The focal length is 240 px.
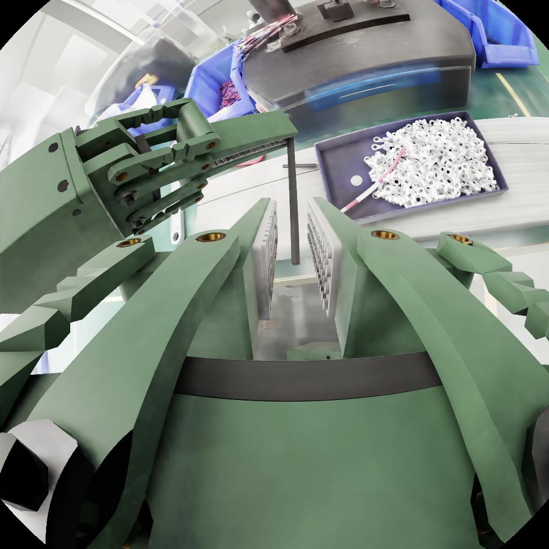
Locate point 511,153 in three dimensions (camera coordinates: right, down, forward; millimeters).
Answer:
(261, -134, 153)

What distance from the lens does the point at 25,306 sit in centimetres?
9.5

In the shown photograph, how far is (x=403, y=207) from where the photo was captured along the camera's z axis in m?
0.21

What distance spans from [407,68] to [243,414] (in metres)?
0.32

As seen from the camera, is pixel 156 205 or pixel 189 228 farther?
pixel 189 228

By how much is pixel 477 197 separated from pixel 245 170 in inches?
11.23

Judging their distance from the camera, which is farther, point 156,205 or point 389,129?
point 389,129

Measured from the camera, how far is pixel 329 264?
6.3 centimetres

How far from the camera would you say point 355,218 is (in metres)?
0.23

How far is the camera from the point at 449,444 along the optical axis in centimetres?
1.3

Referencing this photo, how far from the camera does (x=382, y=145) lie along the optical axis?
21.5cm

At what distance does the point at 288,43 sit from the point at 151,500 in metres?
0.41

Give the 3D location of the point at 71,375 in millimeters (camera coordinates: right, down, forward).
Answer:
(-18, 9, 15)

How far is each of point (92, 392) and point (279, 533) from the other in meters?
0.02

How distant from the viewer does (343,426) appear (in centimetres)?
1.6

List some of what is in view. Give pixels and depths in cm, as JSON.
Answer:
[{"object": "dark grey hex key", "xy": [295, 225], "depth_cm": 15.0}]

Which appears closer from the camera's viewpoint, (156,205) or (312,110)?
(156,205)

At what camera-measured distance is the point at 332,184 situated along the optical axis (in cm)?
24.0
